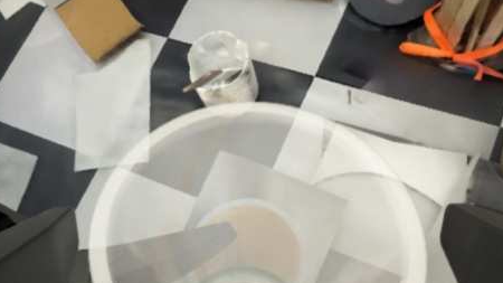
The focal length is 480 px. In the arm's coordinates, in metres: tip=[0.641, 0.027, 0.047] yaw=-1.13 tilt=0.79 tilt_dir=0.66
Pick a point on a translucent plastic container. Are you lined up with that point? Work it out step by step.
Translucent plastic container: pixel (269, 246)
Going straight down, the gripper lands at: (286, 275)
Gap right in the image ≈ -0.005 m
Gap up in the image ≈ 0.009 m
Image right, in the arm's axes = (cos(yaw), sin(yaw)) = (cos(-1.13), sin(-1.13)) = (0.427, -0.904)
Image up, in the arm's axes = (-sin(yaw), cos(yaw)) = (0.904, 0.427)
Move = gap right × image right + gap up × image up = -0.005 × (0.427, -0.904) + 0.009 × (0.904, 0.427) = (0.006, 0.008) m
Goal = tip + move = (0.641, 0.027) + (0.006, 0.008) = (0.647, 0.035) m
Length of the move = √(0.006² + 0.008²) = 0.010 m
Lined up (within 0.02 m)? 0.010 < 0.02, so yes
